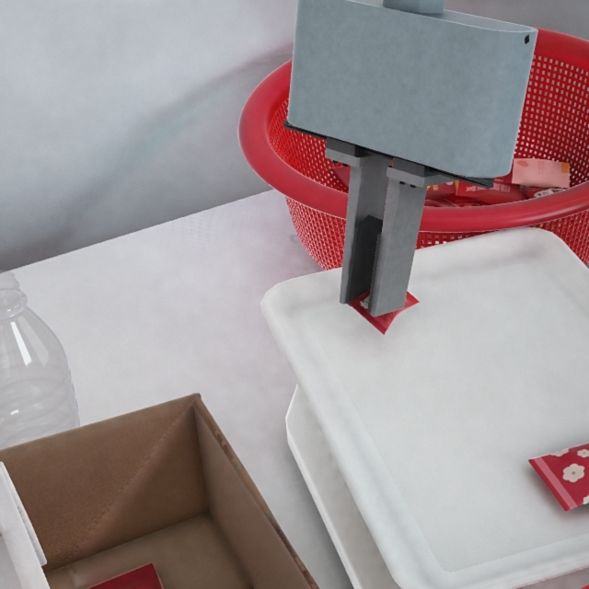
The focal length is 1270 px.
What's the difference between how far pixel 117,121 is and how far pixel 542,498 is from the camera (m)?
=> Approx. 0.432m.
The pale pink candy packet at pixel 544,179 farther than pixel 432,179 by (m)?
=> Approx. 0.367m.
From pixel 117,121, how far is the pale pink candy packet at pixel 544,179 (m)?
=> Approx. 0.381m.
